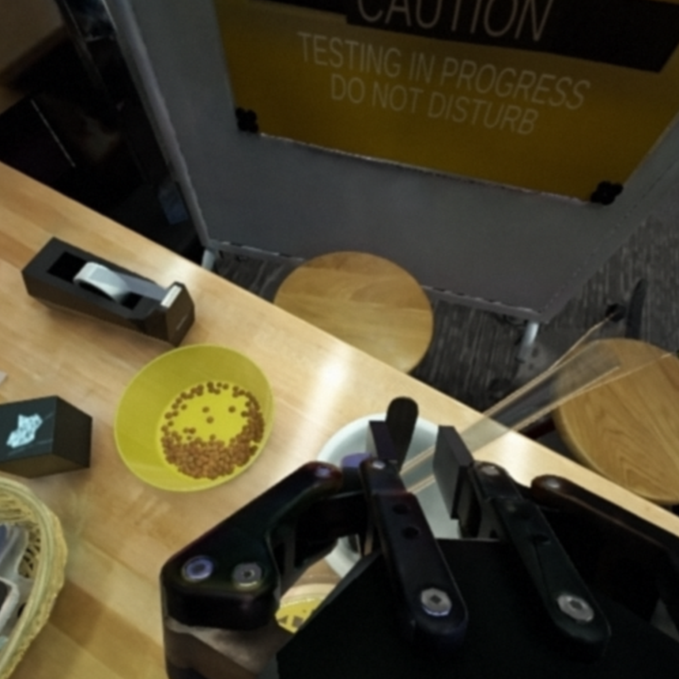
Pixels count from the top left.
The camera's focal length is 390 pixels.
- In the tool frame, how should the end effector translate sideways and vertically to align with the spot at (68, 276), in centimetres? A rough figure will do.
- left by 28 centimetres / up by 7 centimetres
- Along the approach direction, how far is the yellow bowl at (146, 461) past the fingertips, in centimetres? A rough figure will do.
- 12 centimetres
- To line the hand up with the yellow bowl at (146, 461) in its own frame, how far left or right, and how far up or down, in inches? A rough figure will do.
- left by 7 inches / down by 3 inches
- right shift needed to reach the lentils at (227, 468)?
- no
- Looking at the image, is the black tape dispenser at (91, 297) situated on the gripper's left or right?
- left
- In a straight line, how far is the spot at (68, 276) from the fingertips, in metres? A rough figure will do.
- 0.36 metres
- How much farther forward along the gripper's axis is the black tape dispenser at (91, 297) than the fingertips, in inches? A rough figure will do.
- 7 inches
